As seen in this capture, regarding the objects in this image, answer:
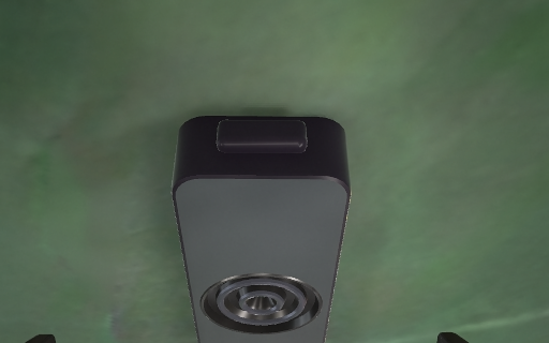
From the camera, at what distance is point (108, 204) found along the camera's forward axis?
182 mm

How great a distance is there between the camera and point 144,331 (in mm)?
245

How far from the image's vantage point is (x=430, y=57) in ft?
0.46

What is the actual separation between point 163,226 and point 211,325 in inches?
1.44

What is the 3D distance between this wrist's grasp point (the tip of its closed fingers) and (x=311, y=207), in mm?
47

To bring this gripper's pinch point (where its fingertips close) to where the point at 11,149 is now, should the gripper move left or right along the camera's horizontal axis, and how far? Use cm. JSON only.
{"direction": "left", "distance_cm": 6.7}

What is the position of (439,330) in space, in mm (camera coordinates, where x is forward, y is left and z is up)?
(246, -68, -65)

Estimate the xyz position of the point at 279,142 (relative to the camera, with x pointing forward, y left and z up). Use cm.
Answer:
(14.3, -0.1, 0.7)

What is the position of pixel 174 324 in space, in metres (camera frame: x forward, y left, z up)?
(0.241, 0.040, -0.061)

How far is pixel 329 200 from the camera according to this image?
0.15 m

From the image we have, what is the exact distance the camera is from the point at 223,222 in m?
0.15

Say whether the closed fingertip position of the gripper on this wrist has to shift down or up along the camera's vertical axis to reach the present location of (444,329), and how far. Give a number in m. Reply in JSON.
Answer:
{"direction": "down", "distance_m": 0.029}

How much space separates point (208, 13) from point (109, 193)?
0.07m

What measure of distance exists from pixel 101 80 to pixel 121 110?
0.034 ft

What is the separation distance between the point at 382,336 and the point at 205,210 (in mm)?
131

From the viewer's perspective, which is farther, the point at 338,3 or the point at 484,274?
the point at 484,274

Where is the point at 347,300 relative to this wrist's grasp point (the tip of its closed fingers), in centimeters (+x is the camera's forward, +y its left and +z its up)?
(11.3, -3.3, -1.3)

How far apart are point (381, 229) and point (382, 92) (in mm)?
59

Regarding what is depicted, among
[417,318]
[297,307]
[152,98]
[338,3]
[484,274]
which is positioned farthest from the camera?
[417,318]

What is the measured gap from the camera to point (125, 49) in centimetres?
13.9

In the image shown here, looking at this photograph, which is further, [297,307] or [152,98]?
[297,307]

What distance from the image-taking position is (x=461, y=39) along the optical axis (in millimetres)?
137

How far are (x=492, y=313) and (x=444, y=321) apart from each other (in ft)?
0.06

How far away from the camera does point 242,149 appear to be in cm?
14.4

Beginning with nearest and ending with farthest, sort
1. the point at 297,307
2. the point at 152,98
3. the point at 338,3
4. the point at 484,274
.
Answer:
the point at 338,3
the point at 152,98
the point at 297,307
the point at 484,274

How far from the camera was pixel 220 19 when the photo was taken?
0.436 feet

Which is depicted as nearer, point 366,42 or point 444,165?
point 366,42
